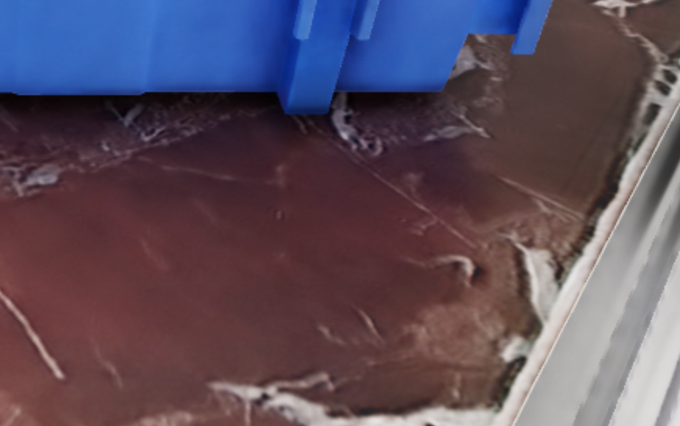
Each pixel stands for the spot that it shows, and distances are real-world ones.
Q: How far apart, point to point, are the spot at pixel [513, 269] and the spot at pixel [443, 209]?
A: roughly 0.028 m
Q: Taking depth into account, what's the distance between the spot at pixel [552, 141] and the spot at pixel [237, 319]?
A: 0.136 m or so.
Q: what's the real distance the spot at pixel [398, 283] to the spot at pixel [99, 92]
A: Best guess: 0.104 m.
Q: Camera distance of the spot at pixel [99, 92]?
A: The depth is 0.340 m.
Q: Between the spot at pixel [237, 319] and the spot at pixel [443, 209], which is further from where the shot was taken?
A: I think the spot at pixel [443, 209].
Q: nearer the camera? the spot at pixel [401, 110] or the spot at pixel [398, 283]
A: Looks like the spot at pixel [398, 283].
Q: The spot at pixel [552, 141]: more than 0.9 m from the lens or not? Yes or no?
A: No
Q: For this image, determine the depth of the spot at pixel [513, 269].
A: I'd estimate 0.323 m.
